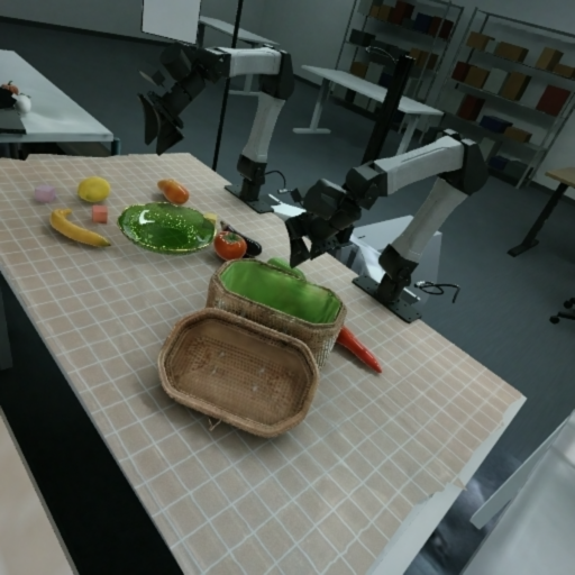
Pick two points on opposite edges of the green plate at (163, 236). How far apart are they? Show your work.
True span ≈ 24.5 cm
Opposite edges: (118, 218), (214, 239)
Span in pixels = √((214 - 118)² + (239 - 218)²) = 98 px
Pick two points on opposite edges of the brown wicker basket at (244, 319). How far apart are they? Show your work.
True span ≈ 27.0 cm
Opposite edges: (176, 322), (319, 379)
Span in pixels = √((319 - 176)² + (379 - 322)²) = 154 px
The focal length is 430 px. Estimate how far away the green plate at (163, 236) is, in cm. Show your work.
Depth = focal length · true span / span in pixels = 430 · 24.5 / 98 = 107.5 cm
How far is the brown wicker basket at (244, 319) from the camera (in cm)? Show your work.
Depth = focal length · true span / span in pixels = 430 · 27.0 / 154 = 75.4 cm
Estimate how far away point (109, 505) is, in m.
1.264
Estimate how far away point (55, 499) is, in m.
1.242
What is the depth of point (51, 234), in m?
1.009
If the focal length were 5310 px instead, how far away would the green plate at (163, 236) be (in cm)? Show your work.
Depth = focal length · true span / span in pixels = 5310 · 24.5 / 98 = 1327.5 cm
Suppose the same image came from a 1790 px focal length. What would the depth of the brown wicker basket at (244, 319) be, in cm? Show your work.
Depth = focal length · true span / span in pixels = 1790 · 27.0 / 154 = 313.8 cm
